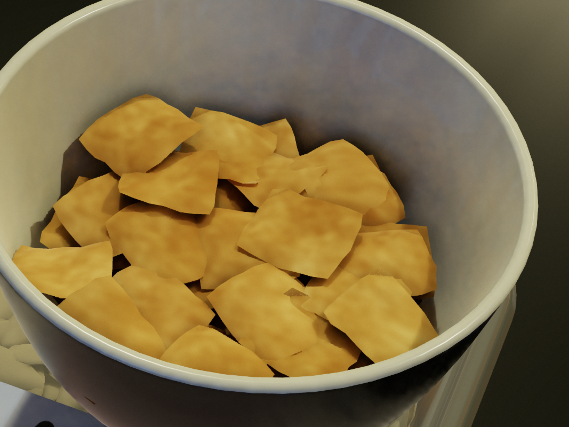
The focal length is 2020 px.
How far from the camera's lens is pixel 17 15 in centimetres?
63.6

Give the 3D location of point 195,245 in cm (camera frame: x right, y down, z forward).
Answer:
(-1.9, 0.7, 42.8)

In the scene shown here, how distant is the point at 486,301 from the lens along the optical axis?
0.39 meters

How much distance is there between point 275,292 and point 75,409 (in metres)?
0.06

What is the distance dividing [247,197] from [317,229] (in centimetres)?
1.9

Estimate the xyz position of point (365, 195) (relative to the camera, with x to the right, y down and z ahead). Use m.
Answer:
(0.018, -0.004, 0.443)

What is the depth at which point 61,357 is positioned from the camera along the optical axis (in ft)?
1.28

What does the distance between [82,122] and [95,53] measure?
1.6cm

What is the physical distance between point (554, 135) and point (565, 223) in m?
0.04

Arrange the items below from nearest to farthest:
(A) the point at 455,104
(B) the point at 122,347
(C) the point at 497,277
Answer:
(B) the point at 122,347, (C) the point at 497,277, (A) the point at 455,104

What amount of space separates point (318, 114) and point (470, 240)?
0.168ft

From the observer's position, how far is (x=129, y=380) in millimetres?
379

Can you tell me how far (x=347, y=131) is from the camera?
0.46 m

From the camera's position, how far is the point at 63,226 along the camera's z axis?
0.43 metres

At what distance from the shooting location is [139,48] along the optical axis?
0.45 m

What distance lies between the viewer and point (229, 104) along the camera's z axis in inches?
18.29

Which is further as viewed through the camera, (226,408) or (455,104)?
(455,104)

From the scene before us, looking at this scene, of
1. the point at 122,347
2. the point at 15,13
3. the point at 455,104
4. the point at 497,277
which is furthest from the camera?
the point at 15,13

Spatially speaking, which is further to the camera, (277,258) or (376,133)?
(376,133)

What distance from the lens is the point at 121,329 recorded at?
0.41m

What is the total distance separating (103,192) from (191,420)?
69mm

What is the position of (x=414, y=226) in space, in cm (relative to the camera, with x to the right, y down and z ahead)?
(2.9, 0.3, 44.4)
